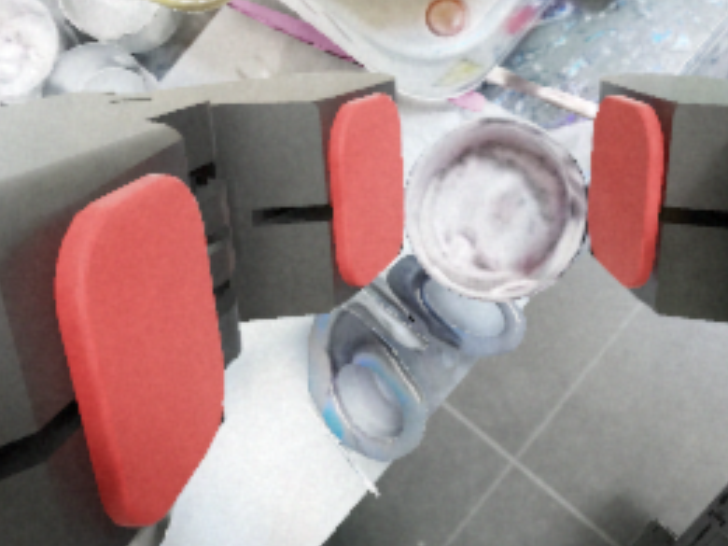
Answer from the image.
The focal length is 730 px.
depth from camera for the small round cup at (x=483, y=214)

178 millimetres

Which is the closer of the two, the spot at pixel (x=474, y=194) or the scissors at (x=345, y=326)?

the spot at pixel (x=474, y=194)

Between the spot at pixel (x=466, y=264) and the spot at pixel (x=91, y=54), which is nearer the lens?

the spot at pixel (x=466, y=264)

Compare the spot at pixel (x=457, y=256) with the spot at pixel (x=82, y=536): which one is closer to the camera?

the spot at pixel (x=82, y=536)

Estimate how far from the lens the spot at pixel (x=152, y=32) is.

307 millimetres

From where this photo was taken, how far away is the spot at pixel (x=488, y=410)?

789 millimetres

